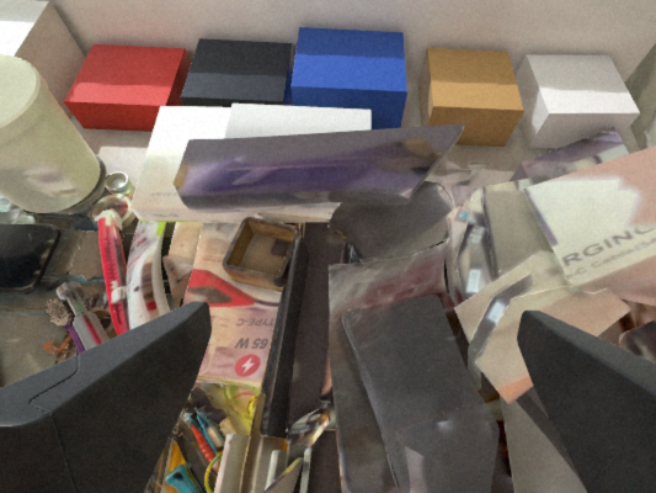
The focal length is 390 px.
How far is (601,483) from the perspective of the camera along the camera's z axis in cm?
7.5

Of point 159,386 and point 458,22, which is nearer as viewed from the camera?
point 159,386

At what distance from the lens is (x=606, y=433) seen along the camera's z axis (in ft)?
0.24

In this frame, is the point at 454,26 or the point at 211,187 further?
the point at 454,26

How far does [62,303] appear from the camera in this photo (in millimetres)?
377

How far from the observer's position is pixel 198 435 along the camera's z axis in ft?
1.08

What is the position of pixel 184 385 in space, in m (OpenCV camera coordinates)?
(-0.034, 0.033, 0.094)

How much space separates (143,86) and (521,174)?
1.464 feet

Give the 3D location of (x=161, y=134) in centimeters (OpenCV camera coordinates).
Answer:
(-16.2, -11.0, 39.7)

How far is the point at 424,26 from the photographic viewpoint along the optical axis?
18.21 inches

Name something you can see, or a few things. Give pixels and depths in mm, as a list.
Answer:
- orange-brown box (490, 97): 436 mm
- red cutter knife (117, 287): 368 mm
- translucent plastic bag (392, 275): 304 mm
- black phone (10, 244): 400 mm

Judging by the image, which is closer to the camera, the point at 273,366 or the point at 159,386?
the point at 159,386

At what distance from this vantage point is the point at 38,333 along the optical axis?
1.239 ft

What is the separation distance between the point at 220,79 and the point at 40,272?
271mm

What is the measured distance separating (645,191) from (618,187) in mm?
23

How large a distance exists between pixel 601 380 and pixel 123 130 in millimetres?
545

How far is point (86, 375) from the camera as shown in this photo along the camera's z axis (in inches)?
2.70

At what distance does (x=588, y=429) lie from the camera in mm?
78
